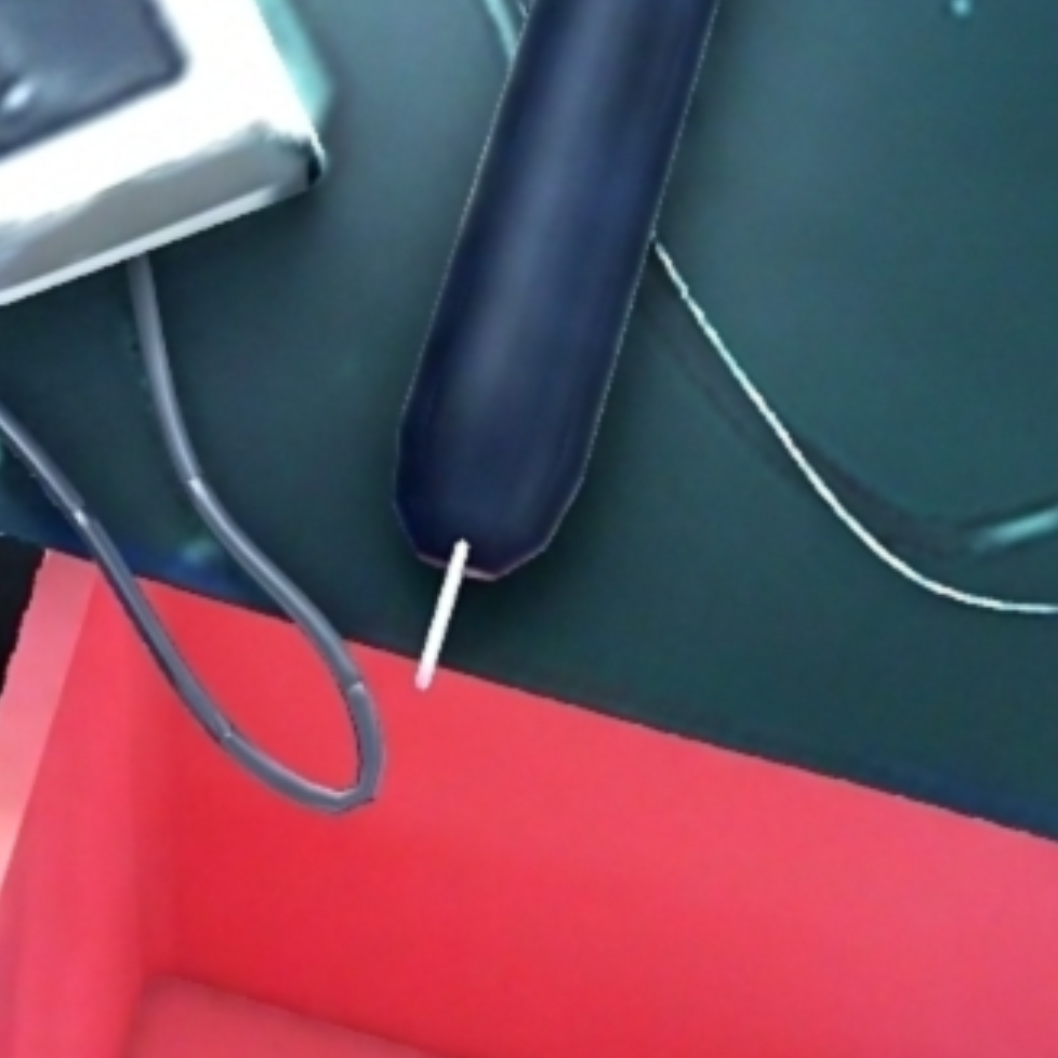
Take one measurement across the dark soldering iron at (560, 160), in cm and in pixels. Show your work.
Real span ≈ 3.5 cm
Endpoints: (487, 139), (664, 190)
Span in the image = √((664 − 487)² + (190 − 139)²) = 184 px
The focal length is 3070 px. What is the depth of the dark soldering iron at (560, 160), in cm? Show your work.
Distance = focal length × real span ÷ span in the image = 3070 × 3.5 ÷ 184 = 58.4 cm
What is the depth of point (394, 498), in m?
0.57
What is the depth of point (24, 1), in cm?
55.3
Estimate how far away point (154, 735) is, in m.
0.79
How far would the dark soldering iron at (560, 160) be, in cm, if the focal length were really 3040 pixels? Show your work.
Distance = focal length × real span ÷ span in the image = 3040 × 3.5 ÷ 184 = 57.8 cm
